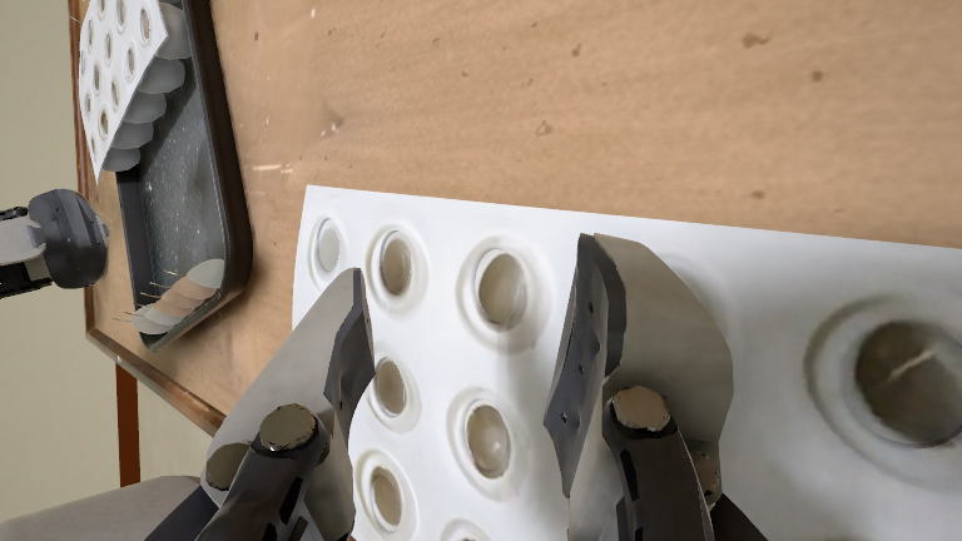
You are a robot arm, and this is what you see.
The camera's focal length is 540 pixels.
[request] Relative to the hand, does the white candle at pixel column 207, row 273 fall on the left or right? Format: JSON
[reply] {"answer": "left"}
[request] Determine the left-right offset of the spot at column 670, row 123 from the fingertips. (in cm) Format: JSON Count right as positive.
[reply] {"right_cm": 7.1}
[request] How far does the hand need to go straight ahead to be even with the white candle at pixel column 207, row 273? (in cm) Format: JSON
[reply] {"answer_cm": 22.9}
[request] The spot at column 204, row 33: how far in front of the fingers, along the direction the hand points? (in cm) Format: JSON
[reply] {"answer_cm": 37.8}
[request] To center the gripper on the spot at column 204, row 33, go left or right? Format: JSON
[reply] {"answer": "left"}
